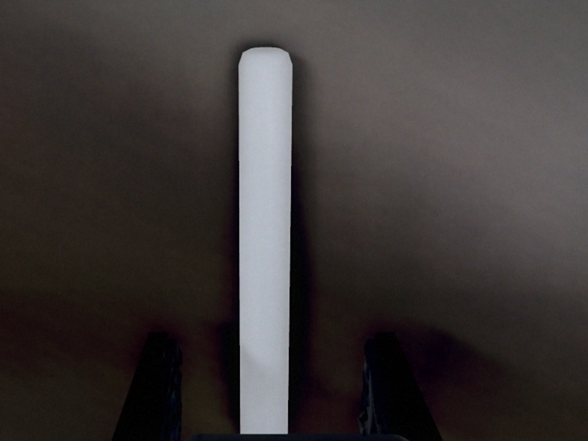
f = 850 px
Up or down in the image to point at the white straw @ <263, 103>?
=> up
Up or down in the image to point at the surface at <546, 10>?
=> up
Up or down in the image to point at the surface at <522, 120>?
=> up
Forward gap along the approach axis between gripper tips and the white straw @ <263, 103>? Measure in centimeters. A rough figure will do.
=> about 1 cm
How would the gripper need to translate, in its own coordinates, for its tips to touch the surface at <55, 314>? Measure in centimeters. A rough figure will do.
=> left: 5 cm, up: 1 cm, forward: 2 cm
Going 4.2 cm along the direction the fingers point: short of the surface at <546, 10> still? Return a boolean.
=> false
